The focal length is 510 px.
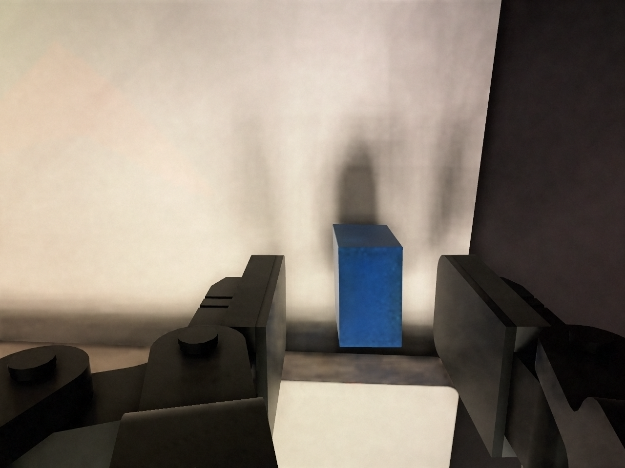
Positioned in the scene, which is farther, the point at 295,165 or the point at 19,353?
the point at 295,165

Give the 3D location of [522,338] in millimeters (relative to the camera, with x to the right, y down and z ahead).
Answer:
(30, 15, 73)

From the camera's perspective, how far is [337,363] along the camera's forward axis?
0.414 ft

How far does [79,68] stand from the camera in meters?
0.113

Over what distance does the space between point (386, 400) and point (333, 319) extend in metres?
0.023

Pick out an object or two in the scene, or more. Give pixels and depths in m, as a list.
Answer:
- blue rectangular block (371, 261): 0.098 m

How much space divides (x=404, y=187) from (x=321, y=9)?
0.141ft

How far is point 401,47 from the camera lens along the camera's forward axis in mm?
111

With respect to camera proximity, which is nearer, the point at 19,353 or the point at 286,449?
the point at 19,353

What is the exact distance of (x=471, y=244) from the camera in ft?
0.426

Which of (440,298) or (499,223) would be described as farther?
(499,223)

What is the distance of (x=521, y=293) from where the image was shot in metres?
0.096

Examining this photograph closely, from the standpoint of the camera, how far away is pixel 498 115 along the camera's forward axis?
4.78 inches

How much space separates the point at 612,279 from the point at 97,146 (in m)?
0.131

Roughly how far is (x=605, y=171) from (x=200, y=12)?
0.102 m

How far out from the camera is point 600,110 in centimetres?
12.1

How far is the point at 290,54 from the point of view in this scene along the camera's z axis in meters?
0.112

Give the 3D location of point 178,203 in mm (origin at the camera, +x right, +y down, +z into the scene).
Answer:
(-31, -7, 121)
